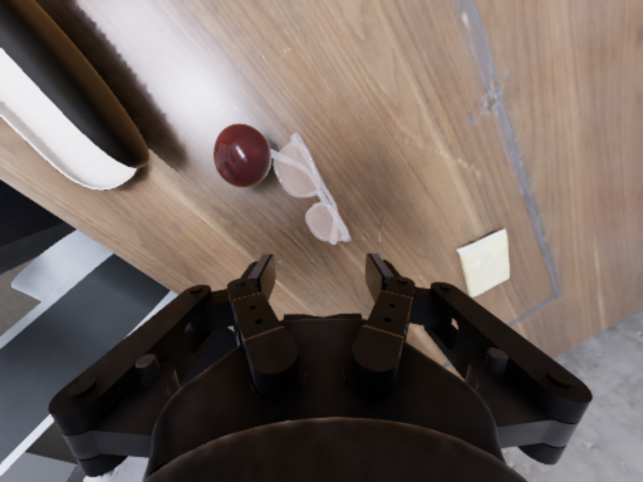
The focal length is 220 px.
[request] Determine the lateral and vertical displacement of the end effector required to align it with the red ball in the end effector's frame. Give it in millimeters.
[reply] 76 to the left; 64 up
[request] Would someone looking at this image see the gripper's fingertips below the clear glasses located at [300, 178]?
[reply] Yes.
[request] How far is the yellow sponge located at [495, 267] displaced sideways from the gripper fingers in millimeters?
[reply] 287 to the right
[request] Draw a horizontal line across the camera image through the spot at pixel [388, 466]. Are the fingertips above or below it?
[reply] Above.
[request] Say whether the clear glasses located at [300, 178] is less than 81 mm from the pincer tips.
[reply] No.
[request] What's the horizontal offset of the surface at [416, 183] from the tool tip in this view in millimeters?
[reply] 129 to the right
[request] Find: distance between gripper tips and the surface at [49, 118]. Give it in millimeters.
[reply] 284
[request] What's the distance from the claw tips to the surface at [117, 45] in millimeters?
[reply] 263
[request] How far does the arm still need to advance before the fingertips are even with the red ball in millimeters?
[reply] 77
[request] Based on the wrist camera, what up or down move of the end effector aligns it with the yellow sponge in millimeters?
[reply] 90 down
